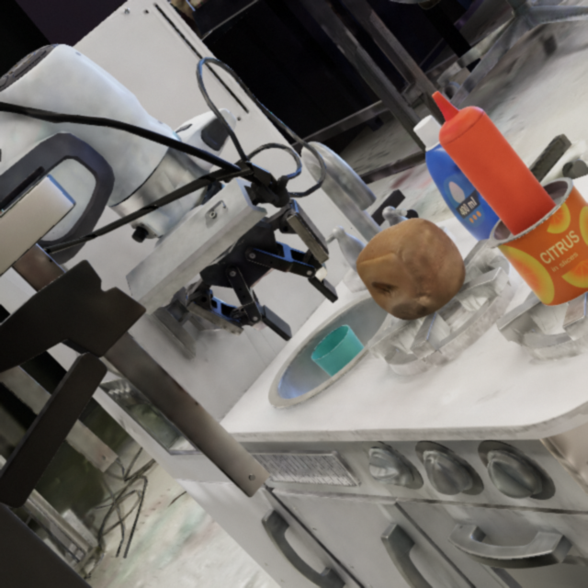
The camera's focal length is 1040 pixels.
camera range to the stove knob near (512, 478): 70.6 centimeters
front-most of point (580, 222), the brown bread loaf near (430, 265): point (580, 222)
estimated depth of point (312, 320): 114.2 centimeters
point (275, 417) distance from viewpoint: 98.3 centimeters
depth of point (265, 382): 108.6 centimeters
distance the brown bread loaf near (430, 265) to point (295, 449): 25.2 centimeters
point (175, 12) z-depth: 112.5 centimeters
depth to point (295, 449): 96.9 centimeters
